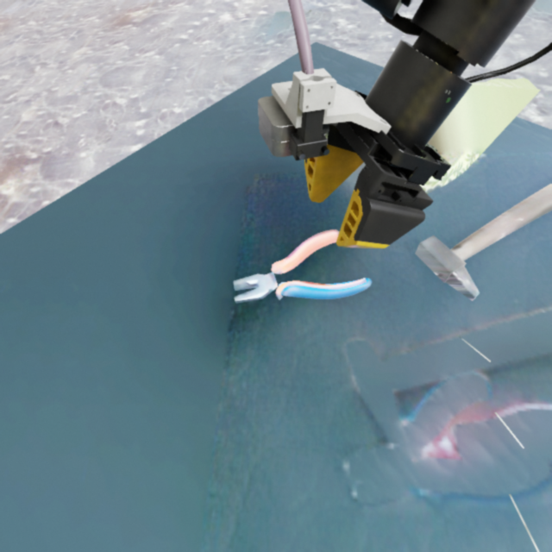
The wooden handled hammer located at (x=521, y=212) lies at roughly 40 centimeters from the camera.
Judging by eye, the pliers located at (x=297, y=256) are 40 centimeters from the camera.
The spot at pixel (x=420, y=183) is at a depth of 24 centimeters.
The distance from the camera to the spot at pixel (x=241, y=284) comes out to 40 centimeters.
